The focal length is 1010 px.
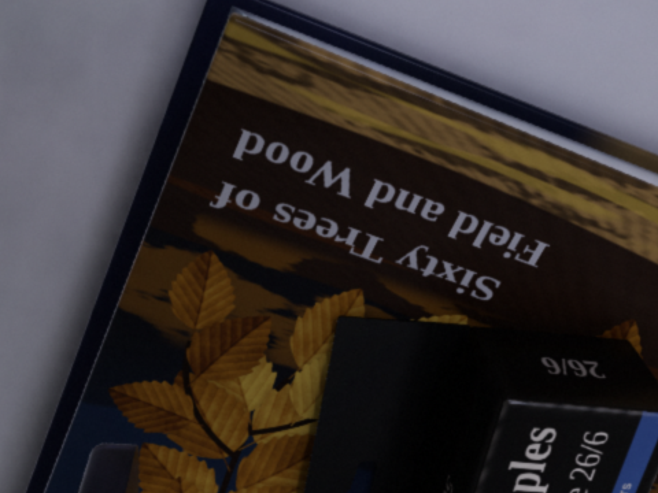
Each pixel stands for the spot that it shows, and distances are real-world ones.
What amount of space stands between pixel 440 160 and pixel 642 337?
0.07 m

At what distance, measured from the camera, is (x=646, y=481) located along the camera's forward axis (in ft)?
0.73

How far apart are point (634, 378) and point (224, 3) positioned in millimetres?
124

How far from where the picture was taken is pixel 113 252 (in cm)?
26.2

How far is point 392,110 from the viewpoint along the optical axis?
0.21 metres

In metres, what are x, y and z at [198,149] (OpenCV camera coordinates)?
(-0.027, -0.020, 0.207)

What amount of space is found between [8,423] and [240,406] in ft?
0.28

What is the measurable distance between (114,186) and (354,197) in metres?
0.07

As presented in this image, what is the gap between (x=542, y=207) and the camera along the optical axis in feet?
0.73

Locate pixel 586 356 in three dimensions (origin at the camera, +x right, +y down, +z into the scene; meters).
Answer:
(0.058, 0.025, 0.229)

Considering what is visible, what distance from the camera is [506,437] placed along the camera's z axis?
0.21m

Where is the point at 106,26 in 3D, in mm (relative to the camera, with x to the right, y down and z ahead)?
(-51, -51, 235)

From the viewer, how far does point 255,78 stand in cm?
20.2

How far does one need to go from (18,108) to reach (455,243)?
10.8 cm

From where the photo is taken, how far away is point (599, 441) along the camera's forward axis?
21.5 centimetres

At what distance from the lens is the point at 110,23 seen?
0.23 m

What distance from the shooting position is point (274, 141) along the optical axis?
20.8 centimetres
